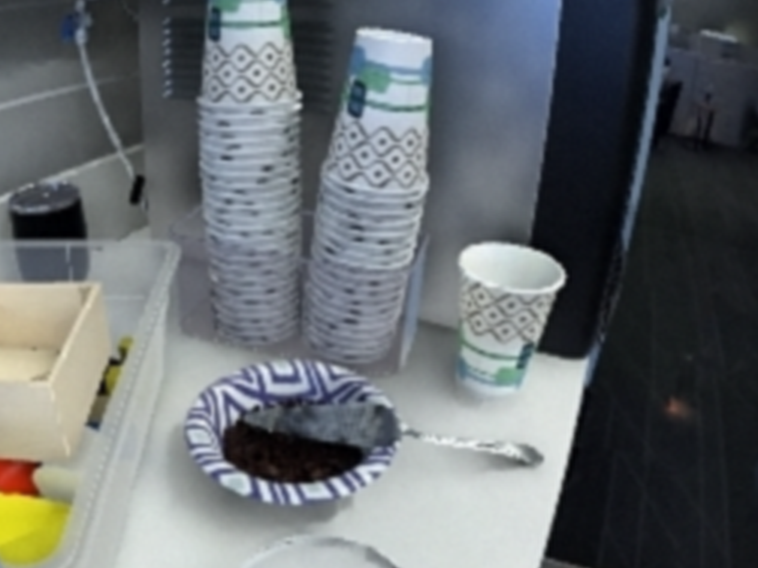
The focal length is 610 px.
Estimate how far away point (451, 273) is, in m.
0.578
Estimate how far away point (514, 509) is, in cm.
38.9
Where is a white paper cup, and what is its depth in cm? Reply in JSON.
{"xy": [526, 294], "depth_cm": 43.6}
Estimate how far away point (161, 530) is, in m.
0.365
